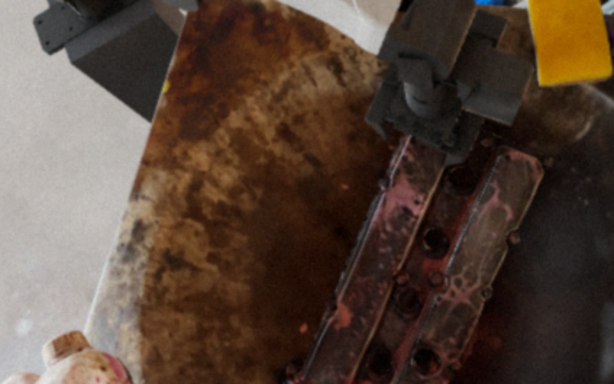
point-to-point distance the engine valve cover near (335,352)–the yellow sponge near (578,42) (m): 0.46
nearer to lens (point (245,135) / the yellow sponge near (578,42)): yellow sponge near (578,42)
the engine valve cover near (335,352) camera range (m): 0.78
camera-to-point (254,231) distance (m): 0.87
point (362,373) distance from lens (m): 0.83
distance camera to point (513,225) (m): 0.74
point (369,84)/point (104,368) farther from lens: point (369,84)
